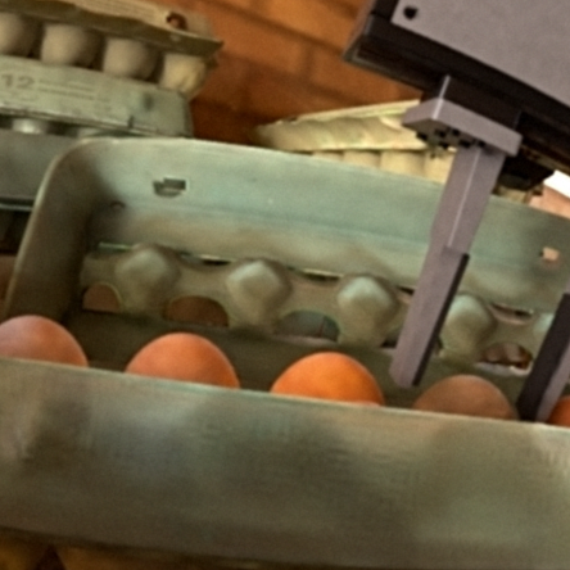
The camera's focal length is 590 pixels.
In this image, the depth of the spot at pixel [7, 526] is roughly four inches.
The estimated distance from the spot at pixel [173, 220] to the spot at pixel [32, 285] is three inches.
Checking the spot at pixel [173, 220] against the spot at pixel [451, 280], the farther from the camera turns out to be the spot at pixel [173, 220].
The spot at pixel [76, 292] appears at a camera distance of ten inches.
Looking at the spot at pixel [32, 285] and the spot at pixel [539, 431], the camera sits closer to the spot at pixel [539, 431].
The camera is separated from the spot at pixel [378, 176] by ten inches.
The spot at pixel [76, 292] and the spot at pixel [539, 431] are eight inches apart.
